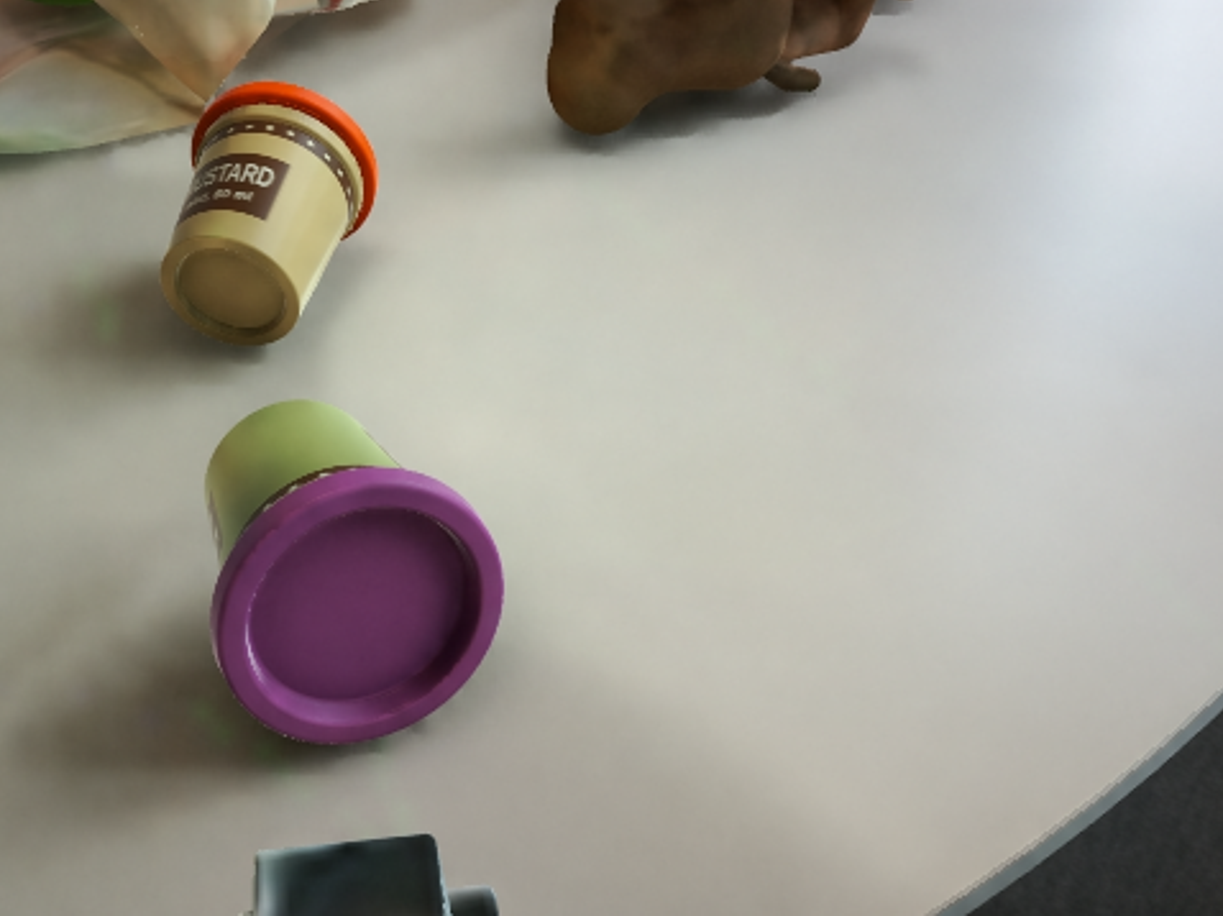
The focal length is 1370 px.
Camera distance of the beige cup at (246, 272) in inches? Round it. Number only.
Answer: 13
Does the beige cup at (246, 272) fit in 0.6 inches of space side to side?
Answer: no
